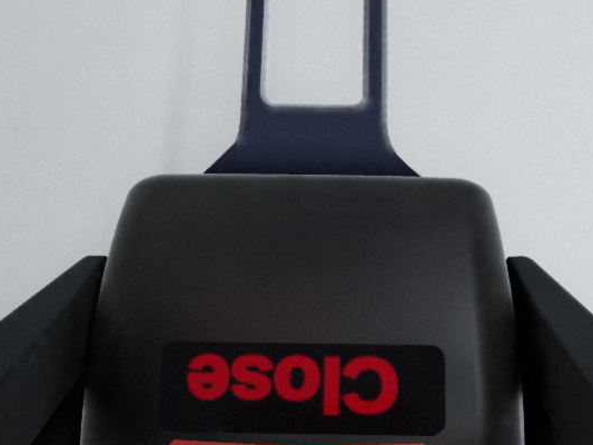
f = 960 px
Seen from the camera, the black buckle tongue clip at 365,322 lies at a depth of 104 millimeters.
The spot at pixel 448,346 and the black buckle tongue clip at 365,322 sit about 9 millimeters from each other.
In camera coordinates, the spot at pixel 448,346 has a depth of 102 millimeters.
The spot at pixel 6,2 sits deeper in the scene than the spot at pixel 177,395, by 109 millimeters.
